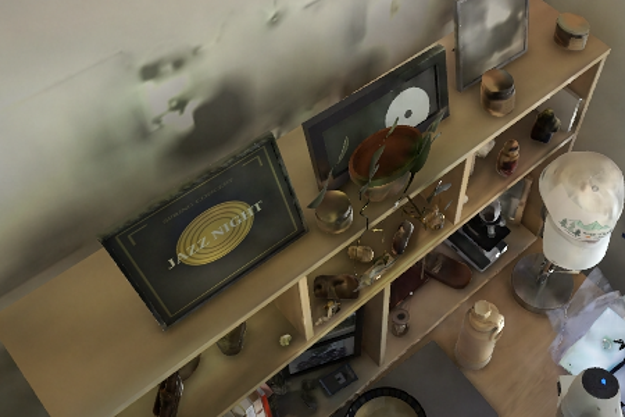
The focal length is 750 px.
(1) what length is the white cap at pixel [572, 206]
Answer in feet.
Solution: 0.9
(2) please estimate depth for the poster at pixel [152, 242]
Answer in feet.
Solution: 3.4
(3) Not the length, the width: how wide is the poster at pixel [152, 242] (feet)?
Solution: 0.9
(4) Any idea how wide the white cap at pixel [572, 206] is (feet)?
Solution: 0.5
(5) How far is the black ornament at pixel [545, 128] from the cream water bottle at pixel [475, 355] (feet)?
Solution: 1.9
